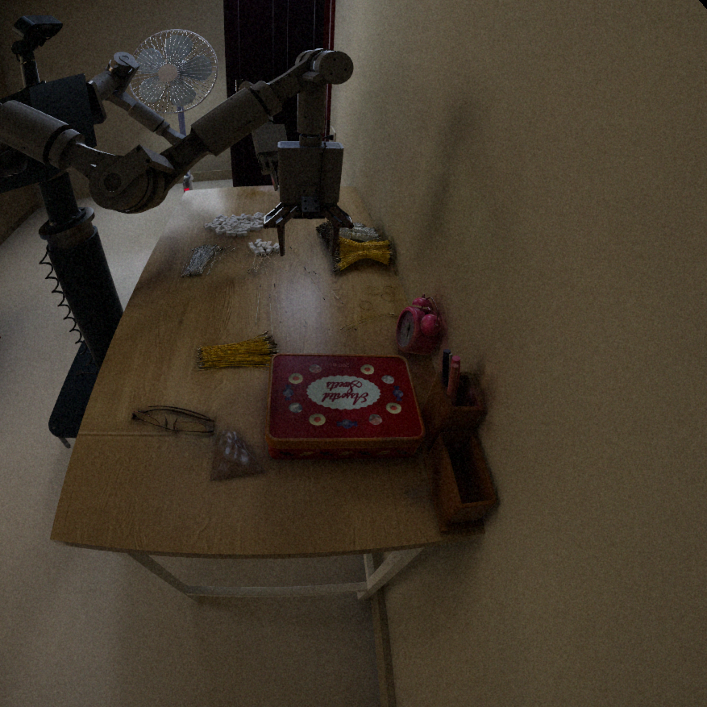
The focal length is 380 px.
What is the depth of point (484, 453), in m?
0.471
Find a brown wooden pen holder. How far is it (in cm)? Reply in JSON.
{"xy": [470, 488], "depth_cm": 49.0}
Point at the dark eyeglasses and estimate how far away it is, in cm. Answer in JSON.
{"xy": [185, 426], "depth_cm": 53.4}
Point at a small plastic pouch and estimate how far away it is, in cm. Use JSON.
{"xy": [227, 446], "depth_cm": 53.6}
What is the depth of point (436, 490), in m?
0.491
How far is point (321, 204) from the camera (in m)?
0.564
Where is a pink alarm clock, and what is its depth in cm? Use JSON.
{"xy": [413, 339], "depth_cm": 61.4}
